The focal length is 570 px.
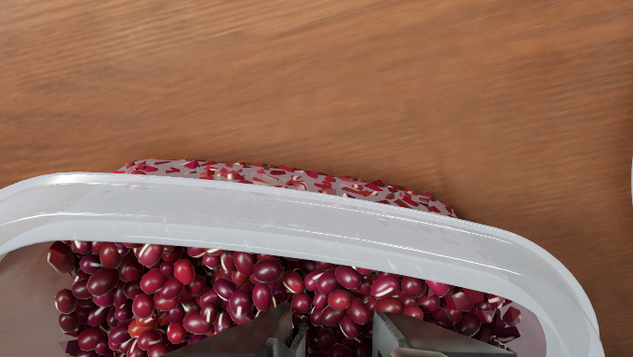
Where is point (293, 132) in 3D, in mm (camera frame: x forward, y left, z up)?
(187, 7, 15)

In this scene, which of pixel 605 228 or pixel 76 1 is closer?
pixel 76 1

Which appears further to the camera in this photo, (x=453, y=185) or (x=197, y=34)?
(x=453, y=185)

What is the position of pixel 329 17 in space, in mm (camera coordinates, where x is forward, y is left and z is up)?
(171, -4, 48)

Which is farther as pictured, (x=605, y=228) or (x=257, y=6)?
(x=605, y=228)

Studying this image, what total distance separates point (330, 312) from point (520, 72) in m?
0.094

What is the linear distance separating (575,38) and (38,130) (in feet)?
0.564

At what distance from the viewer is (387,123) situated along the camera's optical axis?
18.5 centimetres

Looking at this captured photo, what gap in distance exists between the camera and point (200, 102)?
0.183 meters

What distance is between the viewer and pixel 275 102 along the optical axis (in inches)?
7.19

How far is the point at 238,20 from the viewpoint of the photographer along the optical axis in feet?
0.564

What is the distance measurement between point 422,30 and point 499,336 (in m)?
0.092

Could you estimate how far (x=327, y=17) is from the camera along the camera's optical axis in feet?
0.562

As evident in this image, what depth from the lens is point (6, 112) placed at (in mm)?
184

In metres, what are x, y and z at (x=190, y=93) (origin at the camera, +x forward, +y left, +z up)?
(0.182, 0.040, 0.027)

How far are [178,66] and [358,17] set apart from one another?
0.189ft

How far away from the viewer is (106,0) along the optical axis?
0.556 ft

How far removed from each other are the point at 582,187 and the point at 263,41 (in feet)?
0.386

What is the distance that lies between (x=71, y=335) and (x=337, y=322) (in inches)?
3.31

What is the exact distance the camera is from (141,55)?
0.176 meters

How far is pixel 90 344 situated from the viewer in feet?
0.584
